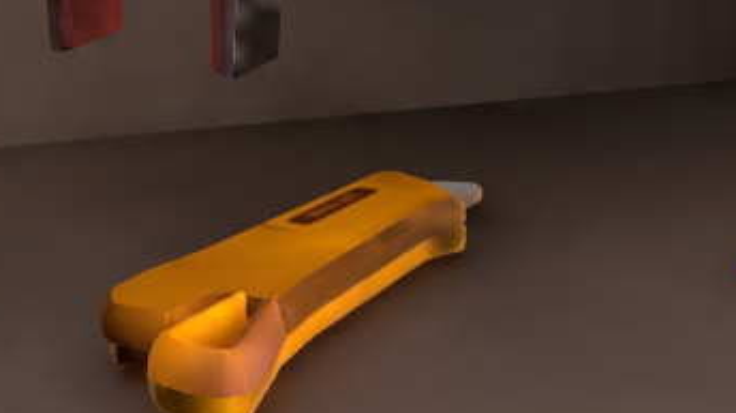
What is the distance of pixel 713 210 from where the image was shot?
1.646ft

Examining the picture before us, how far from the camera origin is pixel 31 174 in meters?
0.538

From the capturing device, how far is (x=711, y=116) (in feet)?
2.057

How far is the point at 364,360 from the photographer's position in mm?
381

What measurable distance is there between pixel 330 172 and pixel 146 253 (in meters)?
0.104

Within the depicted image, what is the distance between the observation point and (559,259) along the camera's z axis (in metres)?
0.454

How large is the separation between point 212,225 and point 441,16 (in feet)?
0.609

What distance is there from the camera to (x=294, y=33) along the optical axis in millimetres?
606

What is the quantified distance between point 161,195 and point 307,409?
17.8 cm

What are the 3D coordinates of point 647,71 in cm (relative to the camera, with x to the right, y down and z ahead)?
(12.5, -6.0, 67.6)

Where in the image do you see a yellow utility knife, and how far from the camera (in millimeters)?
(253, 322), 351 millimeters

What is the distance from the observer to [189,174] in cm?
54.0

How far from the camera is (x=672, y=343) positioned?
1.284 feet

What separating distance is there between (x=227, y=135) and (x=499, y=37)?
129 mm

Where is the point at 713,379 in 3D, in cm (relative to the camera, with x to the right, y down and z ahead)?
(8.5, 4.3, 36.9)
